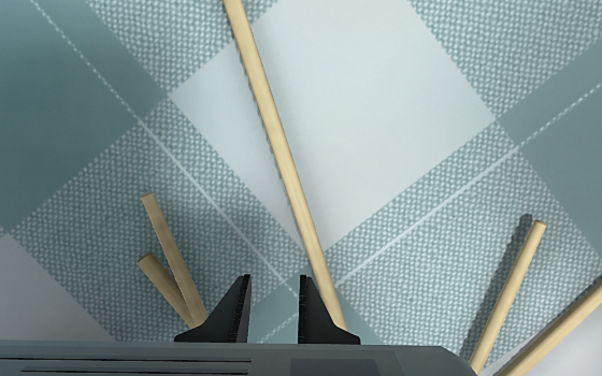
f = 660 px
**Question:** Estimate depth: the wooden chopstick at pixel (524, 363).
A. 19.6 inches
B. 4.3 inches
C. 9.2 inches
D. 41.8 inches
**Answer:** C. 9.2 inches

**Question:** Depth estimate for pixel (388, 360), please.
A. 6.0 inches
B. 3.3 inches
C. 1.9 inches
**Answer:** C. 1.9 inches

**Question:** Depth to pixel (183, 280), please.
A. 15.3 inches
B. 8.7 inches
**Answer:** B. 8.7 inches

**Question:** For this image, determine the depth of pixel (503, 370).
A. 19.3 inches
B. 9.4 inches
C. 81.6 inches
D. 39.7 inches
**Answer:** B. 9.4 inches

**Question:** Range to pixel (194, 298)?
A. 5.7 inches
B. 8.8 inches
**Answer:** B. 8.8 inches

